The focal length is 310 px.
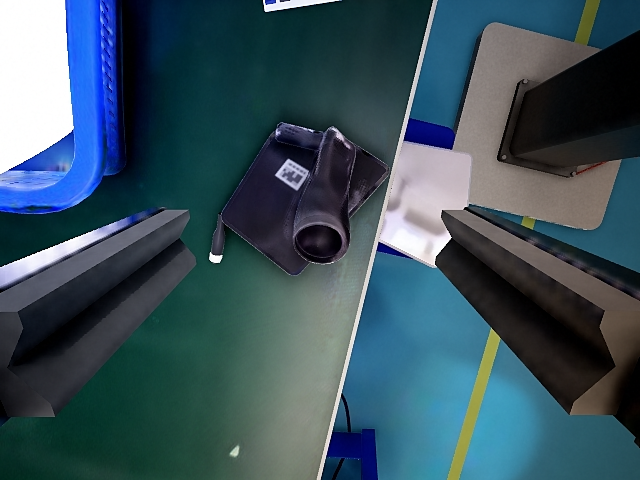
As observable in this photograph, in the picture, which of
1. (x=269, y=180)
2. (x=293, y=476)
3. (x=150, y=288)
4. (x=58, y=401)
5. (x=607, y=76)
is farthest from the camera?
(x=607, y=76)

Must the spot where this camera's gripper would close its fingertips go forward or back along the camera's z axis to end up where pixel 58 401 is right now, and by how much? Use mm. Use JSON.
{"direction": "back", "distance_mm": 69}

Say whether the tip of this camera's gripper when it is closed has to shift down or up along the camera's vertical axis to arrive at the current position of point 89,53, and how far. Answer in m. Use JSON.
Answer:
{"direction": "up", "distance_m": 0.093}

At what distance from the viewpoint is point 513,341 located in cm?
6.4

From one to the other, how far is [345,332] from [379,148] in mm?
163

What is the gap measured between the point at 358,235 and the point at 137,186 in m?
0.19

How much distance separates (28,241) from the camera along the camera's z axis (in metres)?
0.27

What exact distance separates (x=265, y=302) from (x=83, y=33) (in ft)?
0.70

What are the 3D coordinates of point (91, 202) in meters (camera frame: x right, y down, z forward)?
(-0.193, -0.032, 0.263)

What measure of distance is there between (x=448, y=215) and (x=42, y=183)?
240mm

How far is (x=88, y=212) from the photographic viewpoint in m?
0.26

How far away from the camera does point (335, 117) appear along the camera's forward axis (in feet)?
0.85

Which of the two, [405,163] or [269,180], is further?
[405,163]

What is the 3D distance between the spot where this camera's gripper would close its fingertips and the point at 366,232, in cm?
15.6

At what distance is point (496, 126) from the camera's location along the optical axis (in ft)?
2.49

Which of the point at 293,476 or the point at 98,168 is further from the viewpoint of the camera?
the point at 293,476

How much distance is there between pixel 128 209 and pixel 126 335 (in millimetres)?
235

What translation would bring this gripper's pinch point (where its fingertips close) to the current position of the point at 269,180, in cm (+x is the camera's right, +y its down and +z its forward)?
(-3.8, -4.1, 12.5)

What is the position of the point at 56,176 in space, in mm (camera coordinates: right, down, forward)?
(-187, -45, 221)

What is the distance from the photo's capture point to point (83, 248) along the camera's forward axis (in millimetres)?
66

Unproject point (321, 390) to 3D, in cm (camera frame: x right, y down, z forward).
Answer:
(0.1, 13.7, 28.5)

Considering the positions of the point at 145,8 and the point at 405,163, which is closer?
the point at 145,8

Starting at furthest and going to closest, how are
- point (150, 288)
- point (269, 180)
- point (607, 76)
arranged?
point (607, 76)
point (269, 180)
point (150, 288)

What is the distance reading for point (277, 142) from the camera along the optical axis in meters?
0.24

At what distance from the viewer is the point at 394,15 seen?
0.25 m

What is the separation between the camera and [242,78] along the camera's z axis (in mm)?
255

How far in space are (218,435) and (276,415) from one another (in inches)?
2.24
